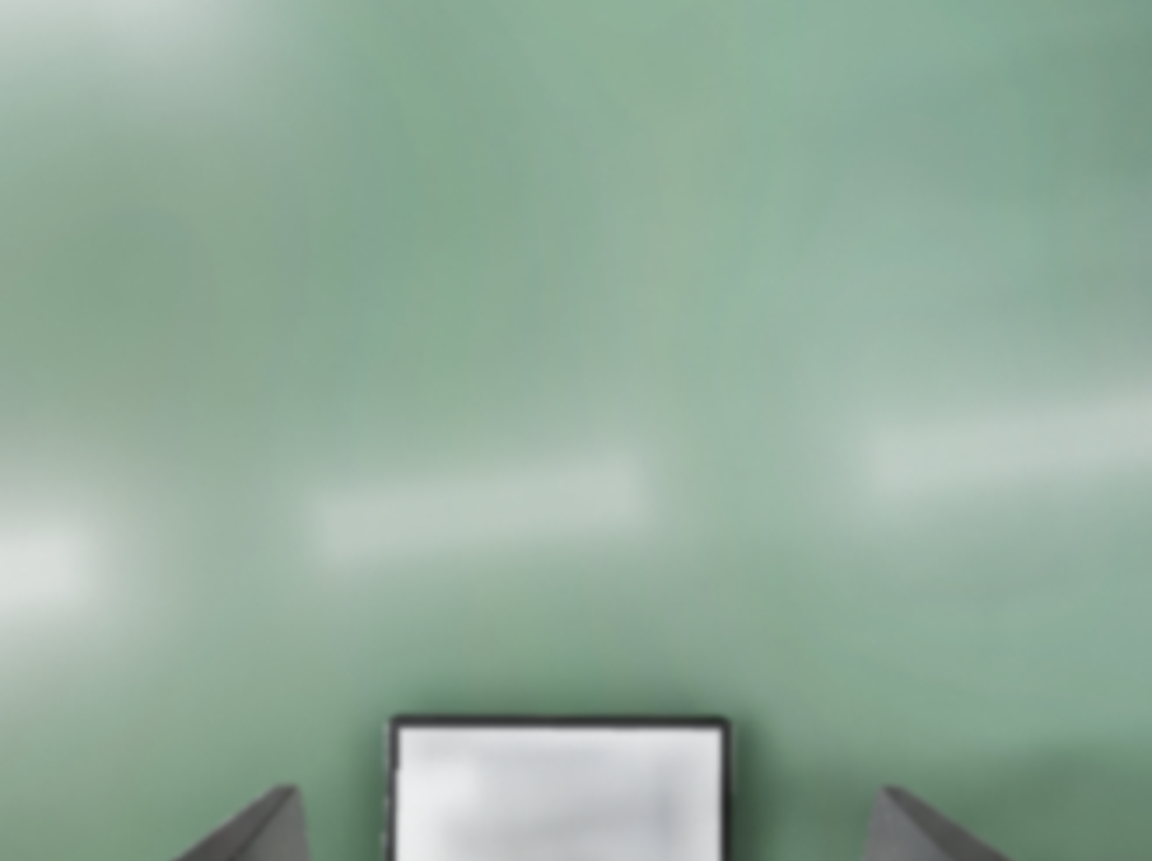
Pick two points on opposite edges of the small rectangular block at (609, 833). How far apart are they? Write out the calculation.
Actual size: about 5.1 cm
Edges: (385, 833), (731, 833)
Size in the image = 731 - 385 = 346 px
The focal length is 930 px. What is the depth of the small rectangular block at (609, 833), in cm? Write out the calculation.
Distance from the camera = focal length * actual size / size in the image = 930 * 5.1 / 346 = 13.7 cm
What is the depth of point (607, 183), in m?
0.148
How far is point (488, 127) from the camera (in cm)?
14.8
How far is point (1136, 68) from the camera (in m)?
0.151
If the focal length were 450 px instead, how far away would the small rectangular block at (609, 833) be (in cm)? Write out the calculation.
Distance from the camera = focal length * actual size / size in the image = 450 * 5.1 / 346 = 6.6 cm
